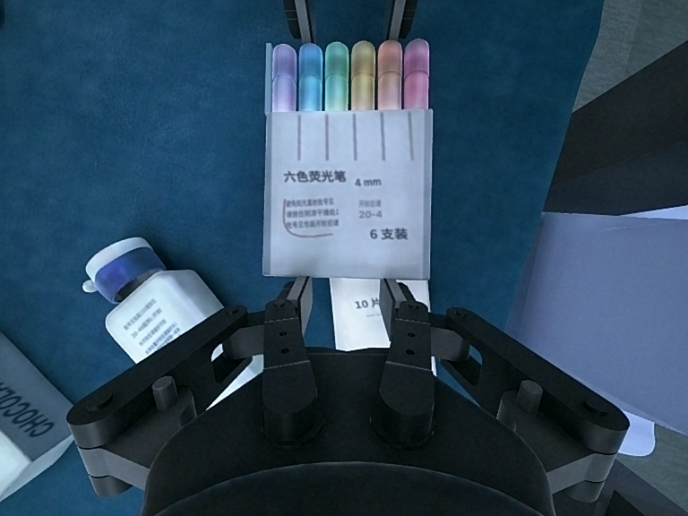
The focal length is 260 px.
> Which one is closer to the lens, the multicolored highlighter pack at pixel (x=324, y=183) or the spot at pixel (x=193, y=504), in this image?
The spot at pixel (x=193, y=504)
> the depth at the spot at pixel (x=203, y=30) (centimetres)? No need to be exact.
23 cm
> Give the depth of the spot at pixel (x=422, y=13) relative to the camera. (Unit: centimetres) No need to be exact.
23 cm
> The spot at pixel (x=98, y=27) is how far from the camera (centimetres)? No need to be exact.
23 cm
> The spot at pixel (x=314, y=66) or the spot at pixel (x=613, y=159): which one is farther away from the camera?
The spot at pixel (x=613, y=159)
> Estimate depth: the spot at pixel (x=236, y=171). (Unit: centimetres) No need to be exact.
23 cm
